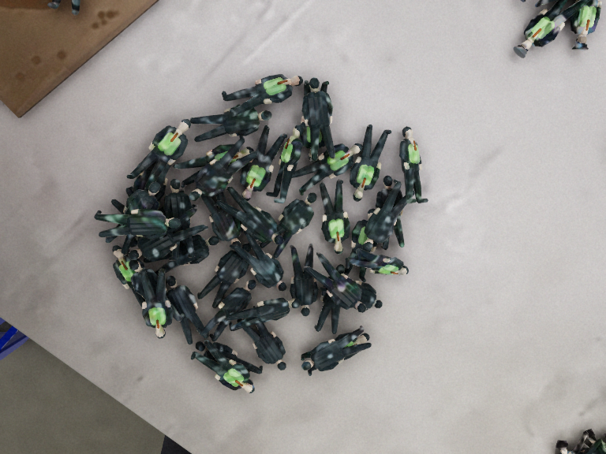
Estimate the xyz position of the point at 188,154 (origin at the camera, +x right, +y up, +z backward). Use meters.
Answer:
(-0.050, 0.032, -0.233)

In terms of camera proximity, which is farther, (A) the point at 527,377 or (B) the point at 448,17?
(A) the point at 527,377

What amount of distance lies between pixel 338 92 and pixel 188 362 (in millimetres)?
145

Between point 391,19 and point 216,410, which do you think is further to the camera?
point 216,410

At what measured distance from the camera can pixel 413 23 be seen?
230 millimetres

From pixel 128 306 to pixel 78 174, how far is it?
0.209 feet

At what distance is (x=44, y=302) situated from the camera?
0.242 metres

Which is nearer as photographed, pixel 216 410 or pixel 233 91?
pixel 233 91

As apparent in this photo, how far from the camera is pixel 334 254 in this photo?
0.824 ft

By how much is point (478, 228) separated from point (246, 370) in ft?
0.425

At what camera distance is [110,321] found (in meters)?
0.247

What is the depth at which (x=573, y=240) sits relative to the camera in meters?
0.263

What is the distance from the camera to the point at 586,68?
0.797ft

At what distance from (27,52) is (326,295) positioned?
0.163 m

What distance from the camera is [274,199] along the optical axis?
23.1 centimetres

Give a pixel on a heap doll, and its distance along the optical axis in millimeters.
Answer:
[176,146], 220 millimeters

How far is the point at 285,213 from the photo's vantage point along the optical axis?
9.39 inches

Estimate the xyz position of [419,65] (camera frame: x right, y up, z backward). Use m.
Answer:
(0.051, 0.072, -0.234)
